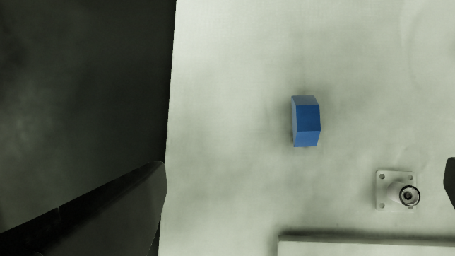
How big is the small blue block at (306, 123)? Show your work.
Actual span ~ 2.1 cm
Opposite edges: (305, 95), (307, 146)
Span in pixels = sqrt((307 - 305)**2 + (146 - 95)**2) = 51 px
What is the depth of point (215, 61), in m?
0.16
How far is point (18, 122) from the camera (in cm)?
16.1
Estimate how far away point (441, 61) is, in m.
0.16
